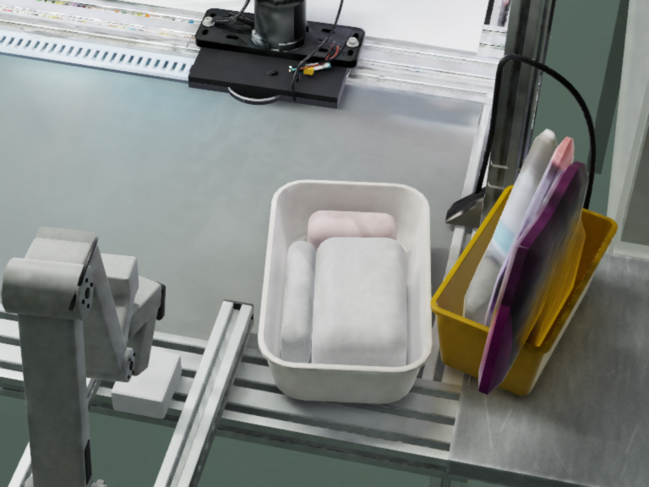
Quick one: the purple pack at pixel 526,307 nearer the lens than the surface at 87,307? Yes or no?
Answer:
no
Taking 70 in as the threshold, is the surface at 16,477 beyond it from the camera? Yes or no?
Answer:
no
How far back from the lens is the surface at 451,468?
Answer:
48.6 in
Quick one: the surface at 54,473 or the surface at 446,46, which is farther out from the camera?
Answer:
the surface at 446,46
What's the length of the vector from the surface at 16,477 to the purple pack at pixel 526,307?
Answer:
18.1 in
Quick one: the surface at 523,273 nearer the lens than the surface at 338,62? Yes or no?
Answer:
yes
